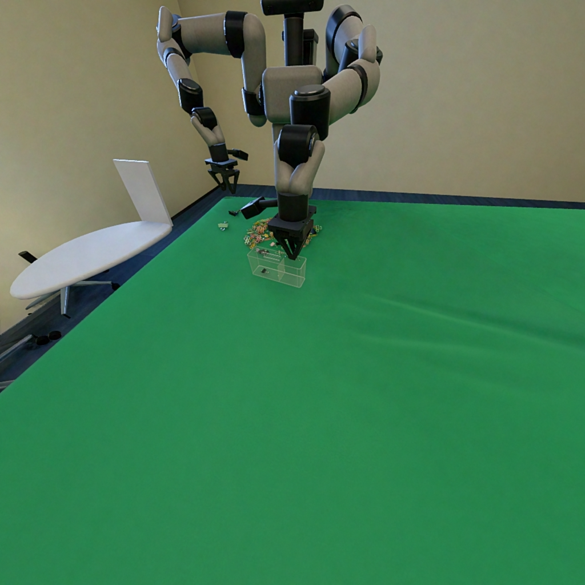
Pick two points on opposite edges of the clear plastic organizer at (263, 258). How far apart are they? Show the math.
Actual span: about 14.9 cm
Edges: (248, 259), (305, 273)
Span in pixels = sqrt((305 - 248)^2 + (273 - 259)^2) = 59 px
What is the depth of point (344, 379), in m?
0.323
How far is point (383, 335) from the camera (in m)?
0.379
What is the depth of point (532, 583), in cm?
18.9
